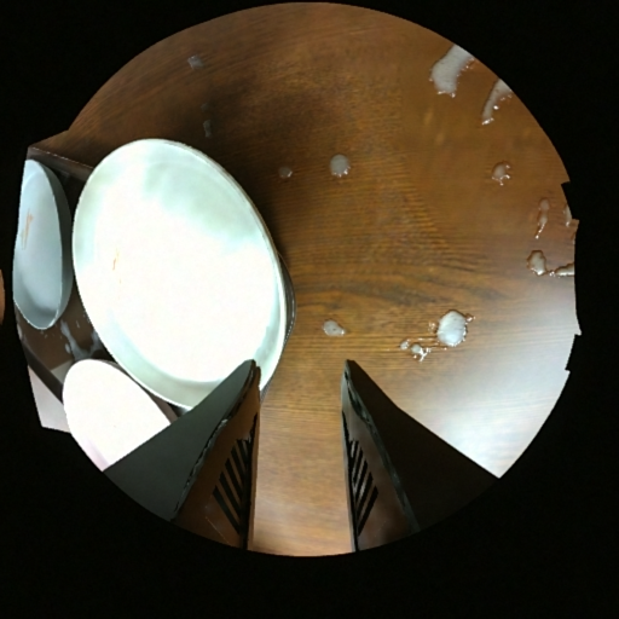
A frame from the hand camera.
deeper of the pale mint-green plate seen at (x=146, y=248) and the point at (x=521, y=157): the pale mint-green plate seen at (x=146, y=248)
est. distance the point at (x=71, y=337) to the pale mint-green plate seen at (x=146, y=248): 182 millimeters
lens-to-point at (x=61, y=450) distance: 11 millimeters
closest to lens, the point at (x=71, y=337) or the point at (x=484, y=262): the point at (x=484, y=262)
